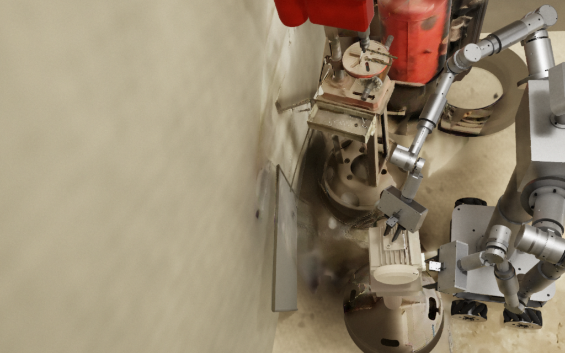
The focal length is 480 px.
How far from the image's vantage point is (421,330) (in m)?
2.421

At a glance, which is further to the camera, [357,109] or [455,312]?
[455,312]

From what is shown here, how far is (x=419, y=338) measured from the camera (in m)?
2.421

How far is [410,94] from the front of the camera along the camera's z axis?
307.2 cm

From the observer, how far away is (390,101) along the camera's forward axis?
3.265 metres

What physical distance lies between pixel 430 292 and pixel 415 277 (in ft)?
3.026

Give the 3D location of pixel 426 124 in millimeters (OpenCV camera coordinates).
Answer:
(444, -160, 1476)

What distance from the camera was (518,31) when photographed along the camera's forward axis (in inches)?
59.63

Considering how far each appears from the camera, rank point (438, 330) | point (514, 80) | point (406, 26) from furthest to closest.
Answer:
1. point (514, 80)
2. point (438, 330)
3. point (406, 26)

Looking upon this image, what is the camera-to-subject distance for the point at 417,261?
1654 mm

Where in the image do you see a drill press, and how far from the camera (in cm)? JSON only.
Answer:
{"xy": [340, 16], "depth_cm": 184.5}

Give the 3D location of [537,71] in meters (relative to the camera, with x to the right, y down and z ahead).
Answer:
(0.848, -0.350, 1.598)

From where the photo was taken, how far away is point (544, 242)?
1.277 m

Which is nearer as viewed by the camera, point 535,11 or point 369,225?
point 535,11

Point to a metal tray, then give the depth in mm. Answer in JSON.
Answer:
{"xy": [331, 126], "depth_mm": 2308}

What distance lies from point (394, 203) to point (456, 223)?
121.3 cm

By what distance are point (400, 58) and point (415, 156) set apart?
52.72 inches

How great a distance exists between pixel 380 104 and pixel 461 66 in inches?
29.60

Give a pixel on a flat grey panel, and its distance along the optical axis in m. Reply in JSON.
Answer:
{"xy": [282, 204], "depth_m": 2.591}

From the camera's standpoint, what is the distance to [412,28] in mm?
2406

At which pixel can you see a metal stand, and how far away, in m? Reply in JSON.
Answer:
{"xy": [372, 150], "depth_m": 2.528}
